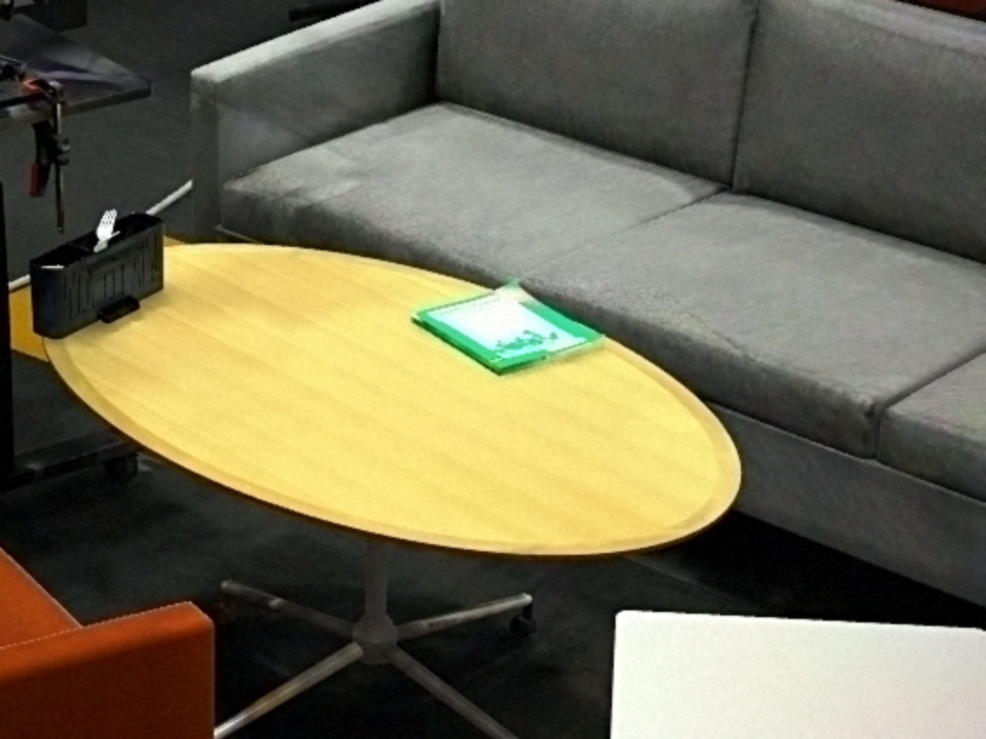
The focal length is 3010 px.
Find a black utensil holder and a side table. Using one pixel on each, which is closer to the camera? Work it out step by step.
Black utensil holder: at (131, 273), depth: about 454.7 cm
Side table: at (731, 713), depth: about 329.4 cm
Compare the depths: 329.4 < 454.7
Answer: side table
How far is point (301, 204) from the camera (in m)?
5.282
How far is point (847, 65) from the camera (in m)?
5.132
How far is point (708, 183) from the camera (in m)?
5.397
